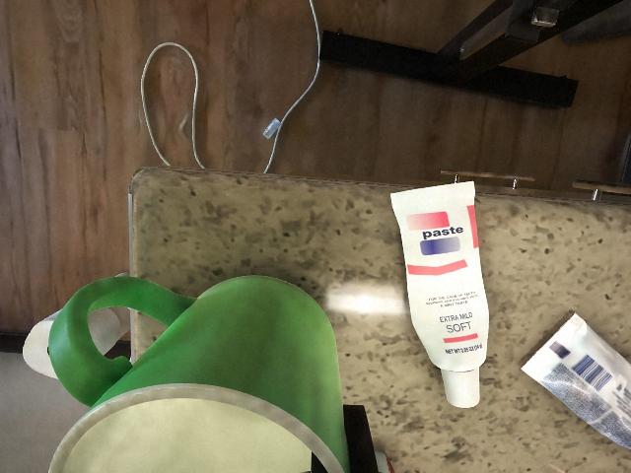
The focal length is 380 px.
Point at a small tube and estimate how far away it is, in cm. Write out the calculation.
Pixel: (595, 379)
Endpoints: (573, 411), (620, 354)
Apparent size = √((620 − 573)² + (411 − 354)²) = 74 px
True size ≈ 3.6 cm
Distance from the camera = focal length × true size / apparent size = 380 × 3.6 / 74 = 18.5 cm
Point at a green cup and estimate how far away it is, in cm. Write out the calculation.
Pixel: (280, 371)
Endpoints: (55, 373), (340, 373)
Apparent size = 340 − 55 = 285 px
True size ≈ 8.1 cm
Distance from the camera = focal length × true size / apparent size = 380 × 8.1 / 285 = 10.8 cm
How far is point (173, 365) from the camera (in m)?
0.094
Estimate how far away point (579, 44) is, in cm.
94.4
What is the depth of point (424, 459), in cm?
20.3
